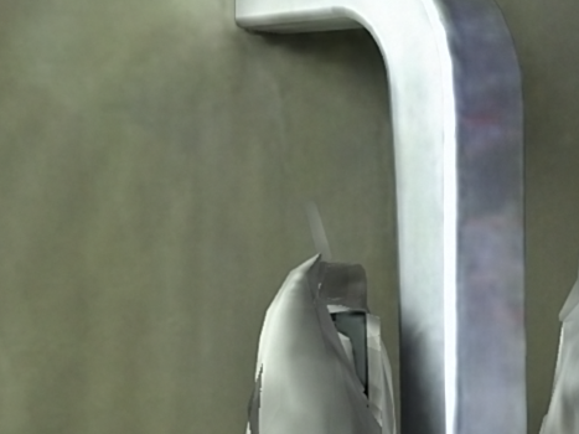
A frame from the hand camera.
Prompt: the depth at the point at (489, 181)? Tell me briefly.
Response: The depth of the point at (489, 181) is 11.1 centimetres.

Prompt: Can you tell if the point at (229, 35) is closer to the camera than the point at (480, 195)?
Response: no

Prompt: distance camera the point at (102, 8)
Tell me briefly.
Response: The point at (102, 8) appears at a camera distance of 12.4 centimetres.

